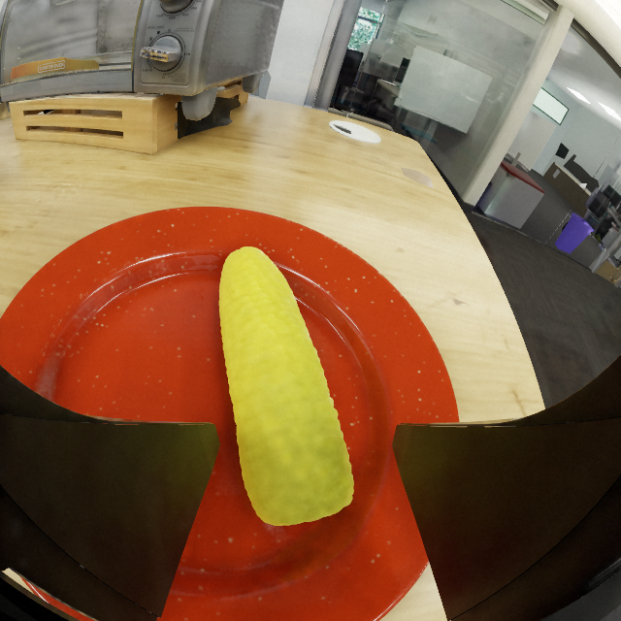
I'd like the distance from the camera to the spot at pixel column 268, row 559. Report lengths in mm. Its depth is about 101 mm.
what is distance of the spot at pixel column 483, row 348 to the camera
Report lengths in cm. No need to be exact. Somewhere near 21 cm.
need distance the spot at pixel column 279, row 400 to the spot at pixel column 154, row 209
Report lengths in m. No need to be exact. About 0.20 m apart.
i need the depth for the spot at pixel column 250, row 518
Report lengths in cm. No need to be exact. Roughly 11 cm from the viewpoint.
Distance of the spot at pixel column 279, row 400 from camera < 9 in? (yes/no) yes
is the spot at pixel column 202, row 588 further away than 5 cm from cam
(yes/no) yes
